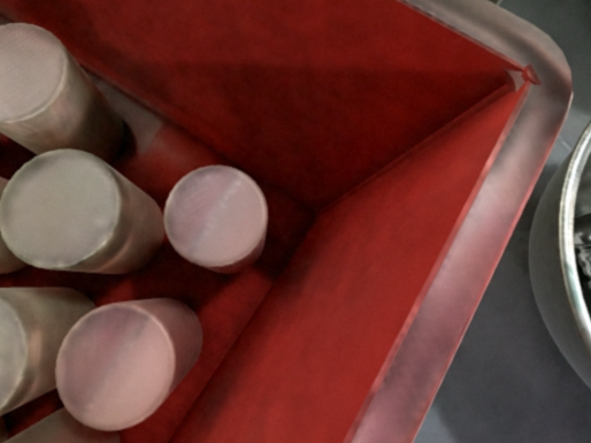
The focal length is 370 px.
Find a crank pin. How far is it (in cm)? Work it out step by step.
Pixel: (125, 357)
Edge pixels: (73, 417), (172, 299)
Apparent size = sqrt((172 - 73)^2 + (417 - 299)^2) = 154 px
Real size: about 6.7 cm
Depth = focal length * real size / apparent size = 370 * 6.7 / 154 = 16.1 cm
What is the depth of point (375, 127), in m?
0.152
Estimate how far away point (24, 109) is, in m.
0.169
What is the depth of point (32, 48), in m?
0.176
